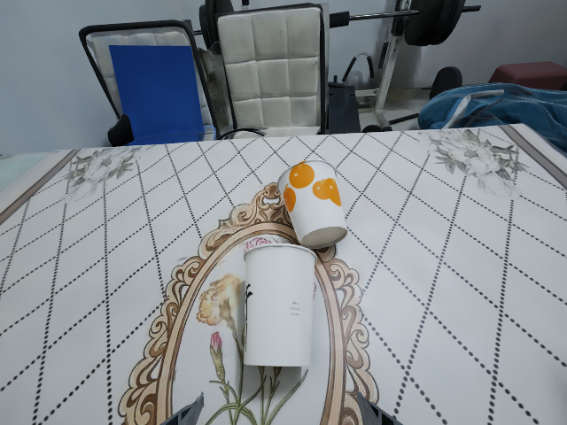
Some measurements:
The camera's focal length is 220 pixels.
Q1. What distance is the surface at (219, 155) from the camera at? (in inches)
A1. About 16.0 in

Q2. whats closer to the camera the white paper cup located at (277, 270) or the surface at (471, 306)
A2. The white paper cup located at (277, 270)

Q3. Distance of the surface at (502, 345) from the lens? (in inches)
A3. About 7.7 in

Q4. Please identify which of the surface at (451, 328) and the surface at (496, 181) is nearest the camera.
A4. The surface at (451, 328)

